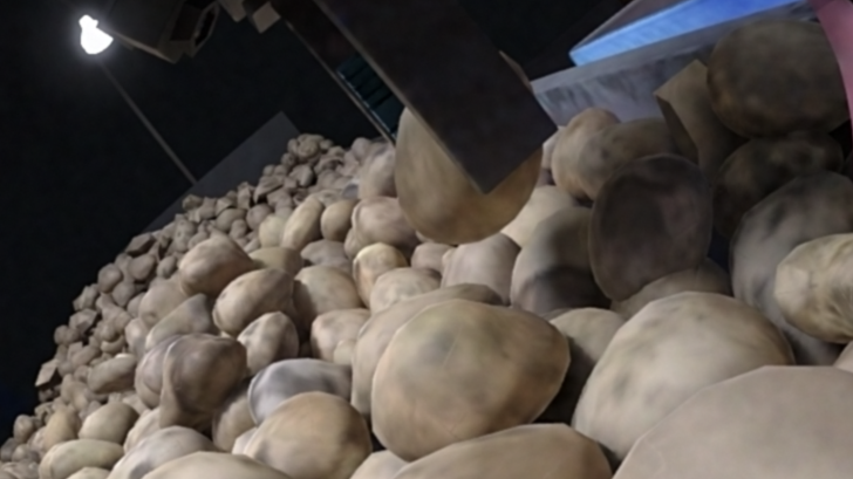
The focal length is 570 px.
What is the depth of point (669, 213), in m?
0.138
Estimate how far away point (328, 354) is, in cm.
28.7
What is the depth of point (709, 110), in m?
0.178
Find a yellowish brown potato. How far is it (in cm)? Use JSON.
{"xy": [444, 347], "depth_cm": 11.4}
